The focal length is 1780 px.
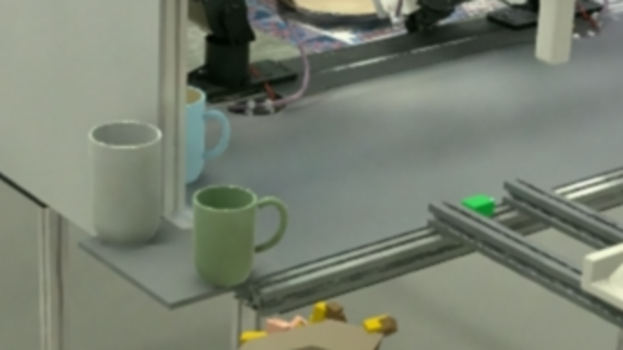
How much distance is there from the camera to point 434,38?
8.809 ft

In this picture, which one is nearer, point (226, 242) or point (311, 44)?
point (226, 242)

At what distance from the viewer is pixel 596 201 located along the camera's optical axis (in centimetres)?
220.9

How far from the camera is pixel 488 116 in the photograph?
2395mm

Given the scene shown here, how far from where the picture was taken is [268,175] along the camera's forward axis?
2.179 metres

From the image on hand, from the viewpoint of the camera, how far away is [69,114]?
2170 millimetres

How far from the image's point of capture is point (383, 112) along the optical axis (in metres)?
2.390

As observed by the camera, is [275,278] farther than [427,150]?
No

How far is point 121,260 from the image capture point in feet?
6.381

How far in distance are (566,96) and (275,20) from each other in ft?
1.660

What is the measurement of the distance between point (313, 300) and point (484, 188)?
331 mm

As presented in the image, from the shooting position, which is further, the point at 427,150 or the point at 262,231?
the point at 427,150

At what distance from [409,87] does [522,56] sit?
230mm

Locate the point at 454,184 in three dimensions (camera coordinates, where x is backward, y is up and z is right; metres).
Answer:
(-2.179, -0.012, 0.175)

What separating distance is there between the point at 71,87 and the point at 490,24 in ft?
2.759

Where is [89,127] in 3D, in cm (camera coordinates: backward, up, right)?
(-213.8, 5.8, -26.7)

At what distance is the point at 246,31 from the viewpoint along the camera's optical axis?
2.384 m
